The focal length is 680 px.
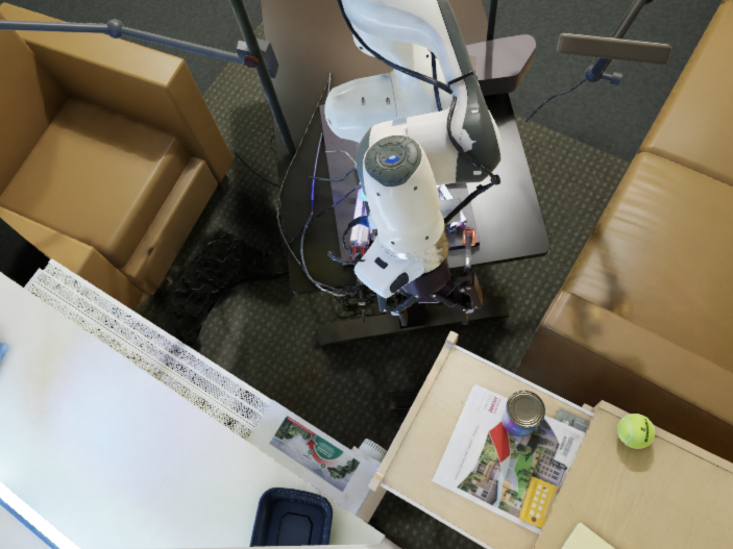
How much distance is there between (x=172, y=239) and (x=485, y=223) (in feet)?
3.740

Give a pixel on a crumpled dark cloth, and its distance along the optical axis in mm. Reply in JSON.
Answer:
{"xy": [220, 276], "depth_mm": 2409}

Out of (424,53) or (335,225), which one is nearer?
(424,53)

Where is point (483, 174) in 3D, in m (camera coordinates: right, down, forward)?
(0.148, -0.128, 0.882)

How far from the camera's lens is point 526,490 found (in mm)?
1414

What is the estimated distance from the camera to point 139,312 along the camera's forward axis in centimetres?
240.1

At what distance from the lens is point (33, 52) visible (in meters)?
2.076

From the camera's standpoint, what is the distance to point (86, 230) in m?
2.040

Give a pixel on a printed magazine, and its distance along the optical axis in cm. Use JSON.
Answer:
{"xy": [502, 468], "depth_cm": 143.4}

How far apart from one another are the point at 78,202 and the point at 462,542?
156.7 centimetres

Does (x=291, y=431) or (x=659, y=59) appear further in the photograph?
(x=291, y=431)

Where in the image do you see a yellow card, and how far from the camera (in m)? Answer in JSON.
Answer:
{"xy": [535, 505], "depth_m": 1.398}

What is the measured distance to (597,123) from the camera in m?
2.528

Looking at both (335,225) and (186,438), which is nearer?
(186,438)

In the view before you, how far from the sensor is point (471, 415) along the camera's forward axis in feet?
4.852

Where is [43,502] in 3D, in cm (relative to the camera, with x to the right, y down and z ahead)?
(-68.9, 48.8, 140.0)

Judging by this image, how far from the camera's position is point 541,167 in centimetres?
248.0

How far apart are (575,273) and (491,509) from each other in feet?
2.349

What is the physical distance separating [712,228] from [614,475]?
2.626 ft

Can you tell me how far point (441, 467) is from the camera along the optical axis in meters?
1.443
